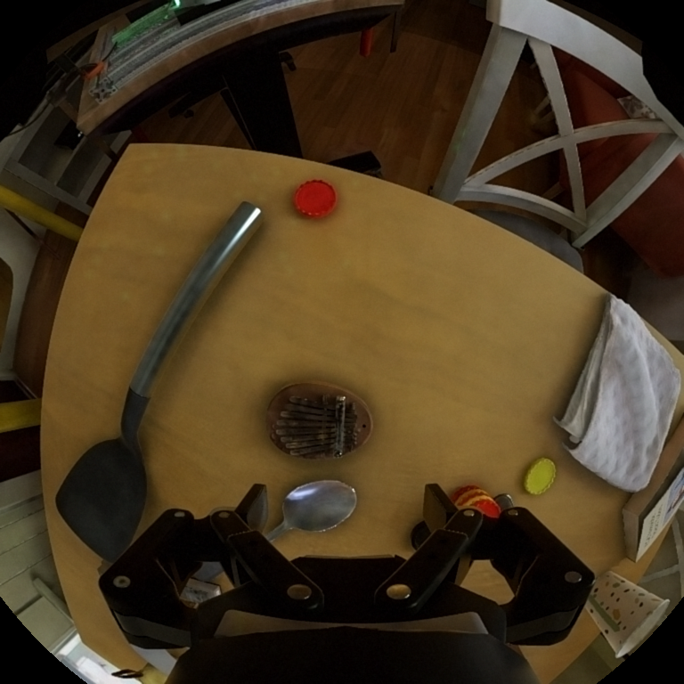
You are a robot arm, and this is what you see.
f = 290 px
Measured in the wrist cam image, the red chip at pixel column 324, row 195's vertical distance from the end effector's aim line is 200 mm up.
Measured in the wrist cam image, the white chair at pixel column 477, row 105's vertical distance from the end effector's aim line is 385 mm up.
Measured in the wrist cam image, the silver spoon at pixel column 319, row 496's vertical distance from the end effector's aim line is 21 mm down.
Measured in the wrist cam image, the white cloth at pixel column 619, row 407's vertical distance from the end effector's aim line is 31 mm up.
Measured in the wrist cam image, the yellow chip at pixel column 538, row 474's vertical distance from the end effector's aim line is 21 mm down.
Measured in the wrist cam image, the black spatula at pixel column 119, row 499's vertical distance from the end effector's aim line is 48 mm down.
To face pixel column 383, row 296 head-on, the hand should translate 27 mm to the right and 122 mm up.
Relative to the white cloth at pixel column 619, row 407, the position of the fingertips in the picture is lower.
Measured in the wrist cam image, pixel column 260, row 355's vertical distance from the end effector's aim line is 80 mm up.
